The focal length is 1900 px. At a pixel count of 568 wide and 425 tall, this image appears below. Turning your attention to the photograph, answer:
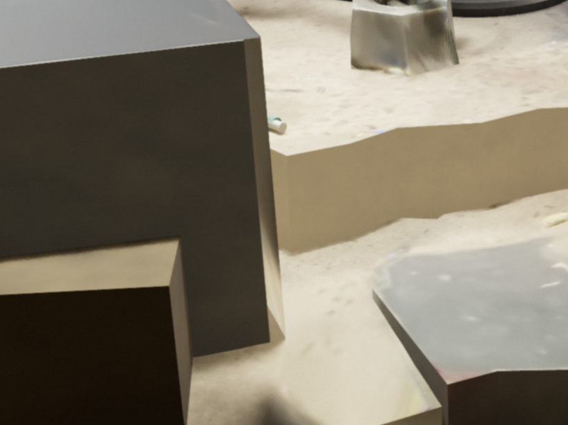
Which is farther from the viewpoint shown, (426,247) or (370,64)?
(370,64)

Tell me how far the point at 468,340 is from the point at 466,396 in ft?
0.348

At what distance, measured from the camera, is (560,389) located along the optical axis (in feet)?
7.290

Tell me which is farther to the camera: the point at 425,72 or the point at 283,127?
the point at 425,72

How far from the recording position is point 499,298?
7.836 feet

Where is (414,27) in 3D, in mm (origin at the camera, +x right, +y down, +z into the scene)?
(191, -271, 2773)

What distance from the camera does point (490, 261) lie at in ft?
8.177

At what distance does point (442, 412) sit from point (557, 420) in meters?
0.139

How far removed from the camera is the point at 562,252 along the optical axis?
2.491m

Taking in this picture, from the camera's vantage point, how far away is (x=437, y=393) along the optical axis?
2226 millimetres

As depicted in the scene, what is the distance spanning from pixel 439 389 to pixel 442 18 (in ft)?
2.501

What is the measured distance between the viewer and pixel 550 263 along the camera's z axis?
2.466m

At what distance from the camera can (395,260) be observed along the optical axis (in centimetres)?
252.6

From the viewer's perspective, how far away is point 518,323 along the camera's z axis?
2.321 m

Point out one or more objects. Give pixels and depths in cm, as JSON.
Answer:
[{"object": "large hex nut", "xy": [426, 31], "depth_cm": 278.2}]

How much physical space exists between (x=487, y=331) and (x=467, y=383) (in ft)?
0.418

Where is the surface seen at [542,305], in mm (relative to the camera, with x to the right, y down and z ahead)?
(322, 116, 2360)

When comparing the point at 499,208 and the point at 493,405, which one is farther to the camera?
the point at 499,208
